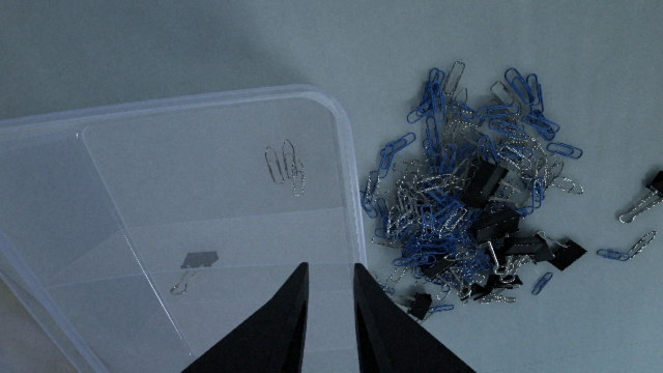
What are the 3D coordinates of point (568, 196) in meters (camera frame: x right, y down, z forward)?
(0.185, 0.008, 0.203)

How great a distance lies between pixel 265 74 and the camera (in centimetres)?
17.0

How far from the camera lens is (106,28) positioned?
0.526 feet

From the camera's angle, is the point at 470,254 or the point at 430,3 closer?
the point at 430,3

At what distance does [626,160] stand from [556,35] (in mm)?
112

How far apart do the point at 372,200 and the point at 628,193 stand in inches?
7.78

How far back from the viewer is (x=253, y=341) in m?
0.057

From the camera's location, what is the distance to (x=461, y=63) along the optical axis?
0.535 ft

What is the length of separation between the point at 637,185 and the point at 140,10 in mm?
367

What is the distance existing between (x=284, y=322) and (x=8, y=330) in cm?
34.1

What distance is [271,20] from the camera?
0.157 m

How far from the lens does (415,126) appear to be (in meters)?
0.182

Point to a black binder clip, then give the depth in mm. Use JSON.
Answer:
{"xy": [486, 176], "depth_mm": 173}

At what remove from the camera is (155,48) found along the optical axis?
0.164 meters

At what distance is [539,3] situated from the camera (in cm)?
15.2

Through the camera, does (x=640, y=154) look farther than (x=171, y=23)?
Yes

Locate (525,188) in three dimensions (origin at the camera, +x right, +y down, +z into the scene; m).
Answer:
(0.150, 0.001, 0.200)

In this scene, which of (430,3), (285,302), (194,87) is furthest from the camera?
(194,87)
